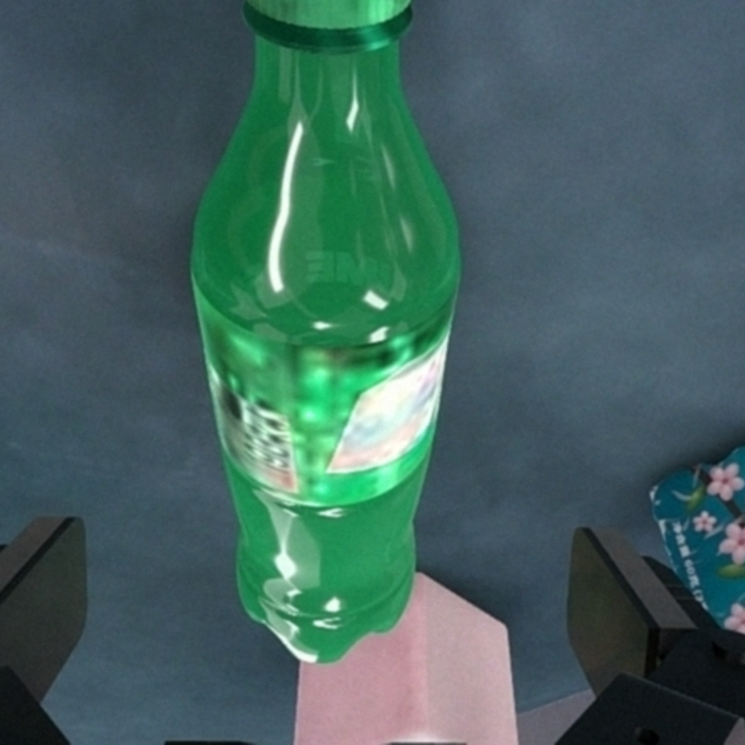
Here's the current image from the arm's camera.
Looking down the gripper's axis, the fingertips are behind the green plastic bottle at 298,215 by 24 millimetres.
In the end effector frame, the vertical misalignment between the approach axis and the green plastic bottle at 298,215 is 61 millimetres up.
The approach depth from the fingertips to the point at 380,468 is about 61 millimetres.
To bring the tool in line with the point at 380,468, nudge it right.
